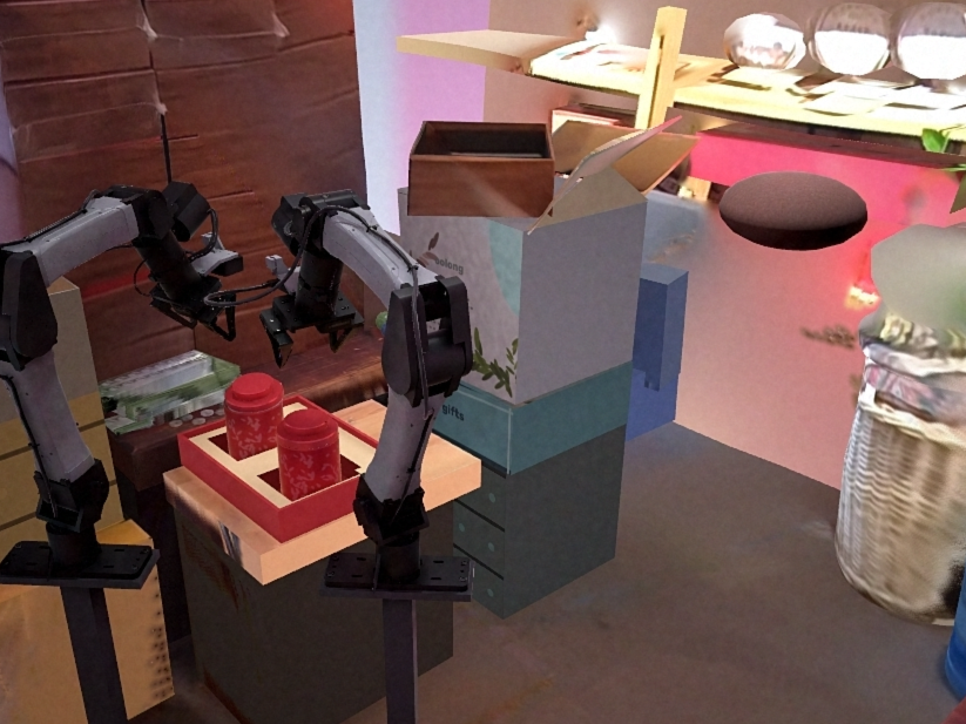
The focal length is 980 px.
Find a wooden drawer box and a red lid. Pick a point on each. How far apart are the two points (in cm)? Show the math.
Wooden drawer box: at (440, 171), depth ≈ 164.8 cm
Red lid: at (268, 393), depth ≈ 159.5 cm
Offset across the image ≈ 46.7 cm
Depth offset = 164.8 − 159.5 = 5.3 cm
Straight-line distance = √(offset across the image² + depth offset²) = √(46.7² + 5.3²) = 47.0 cm
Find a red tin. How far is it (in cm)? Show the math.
Position in the image: (304, 469)
Edges: (279, 472), (340, 463)
Span in the image = √((340 − 279)² + (472 − 463)²) = 62 px
True span ≈ 9.4 cm
Distance = focal length × true span / span in the image = 980 × 9.4 / 62 = 148.6 cm
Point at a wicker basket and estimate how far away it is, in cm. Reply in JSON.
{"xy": [920, 411], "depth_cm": 176.6}
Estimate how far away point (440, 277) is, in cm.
114.5
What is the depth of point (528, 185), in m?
1.65
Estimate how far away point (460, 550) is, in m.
2.01
